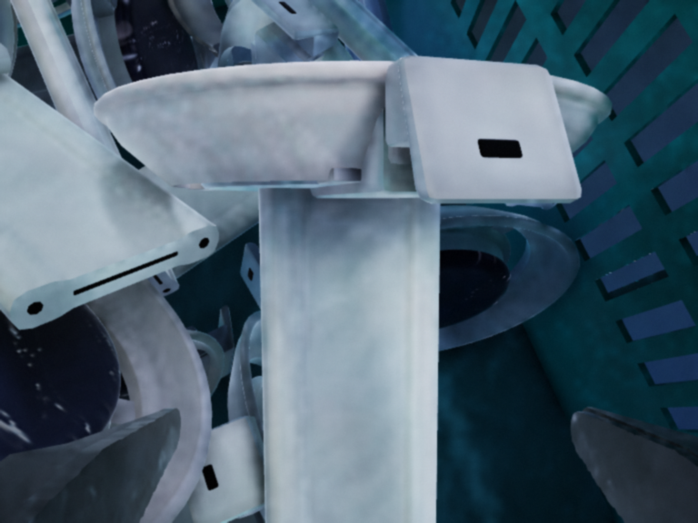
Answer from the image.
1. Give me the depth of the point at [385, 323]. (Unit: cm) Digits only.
16.1
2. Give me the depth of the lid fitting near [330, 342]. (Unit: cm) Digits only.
15.7
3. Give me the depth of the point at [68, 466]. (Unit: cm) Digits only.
7.1
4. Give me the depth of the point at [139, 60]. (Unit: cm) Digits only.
25.5
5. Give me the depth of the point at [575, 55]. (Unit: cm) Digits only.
20.6
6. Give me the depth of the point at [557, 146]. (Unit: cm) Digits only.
8.7
